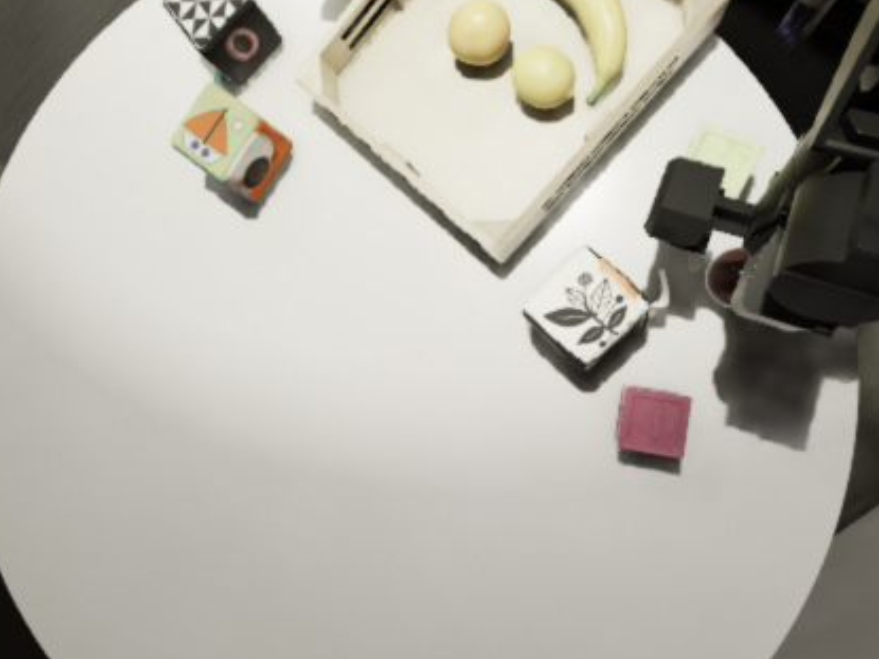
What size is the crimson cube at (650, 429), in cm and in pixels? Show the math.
True size ≈ 5.4 cm
Opposite edges: (647, 453), (657, 390)
Apparent size = √((657 - 647)² + (453 - 390)²) = 64 px
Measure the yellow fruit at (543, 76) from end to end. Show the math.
True size ≈ 5.9 cm
Opposite edges: (510, 76), (576, 76)
Apparent size = 576 - 510 = 66 px
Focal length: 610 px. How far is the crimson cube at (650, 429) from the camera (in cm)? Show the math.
Distance from the camera = focal length · true size / apparent size = 610 · 5.4 / 64 = 51.5 cm
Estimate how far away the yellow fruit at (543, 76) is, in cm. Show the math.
Distance from the camera = focal length · true size / apparent size = 610 · 5.9 / 66 = 54.5 cm
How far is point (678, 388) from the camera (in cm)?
56.0
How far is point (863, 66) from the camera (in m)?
0.275
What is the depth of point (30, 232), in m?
0.751
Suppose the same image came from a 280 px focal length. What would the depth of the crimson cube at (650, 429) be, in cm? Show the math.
Distance from the camera = focal length · true size / apparent size = 280 · 5.4 / 64 = 23.6 cm
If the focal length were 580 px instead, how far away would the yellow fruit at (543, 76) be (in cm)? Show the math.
Distance from the camera = focal length · true size / apparent size = 580 · 5.9 / 66 = 51.8 cm
